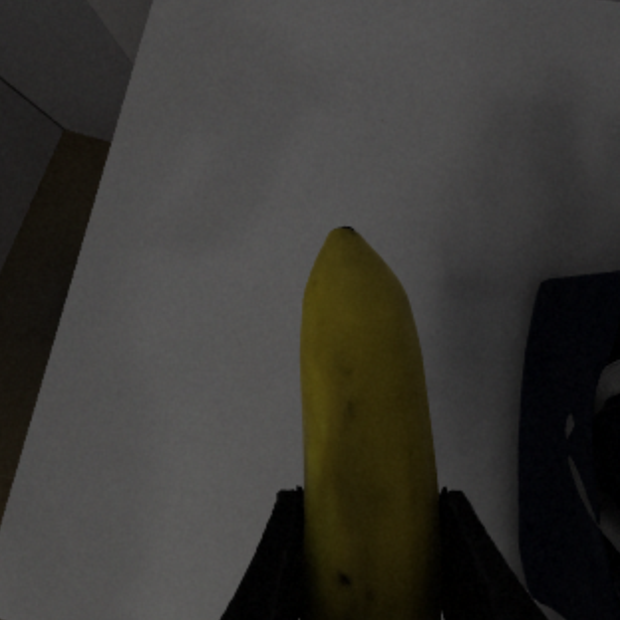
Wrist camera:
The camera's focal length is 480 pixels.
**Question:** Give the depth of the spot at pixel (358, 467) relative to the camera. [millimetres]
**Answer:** Around 109 millimetres.

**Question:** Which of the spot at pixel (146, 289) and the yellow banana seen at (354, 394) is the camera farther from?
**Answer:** The spot at pixel (146, 289).

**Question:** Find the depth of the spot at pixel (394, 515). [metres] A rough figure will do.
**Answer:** Around 0.11 metres.

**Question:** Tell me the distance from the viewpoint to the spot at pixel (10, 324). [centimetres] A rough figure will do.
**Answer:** Around 122 centimetres.

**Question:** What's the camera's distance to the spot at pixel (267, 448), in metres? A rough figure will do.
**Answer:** Around 0.40 metres.

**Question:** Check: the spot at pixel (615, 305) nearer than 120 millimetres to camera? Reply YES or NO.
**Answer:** NO.

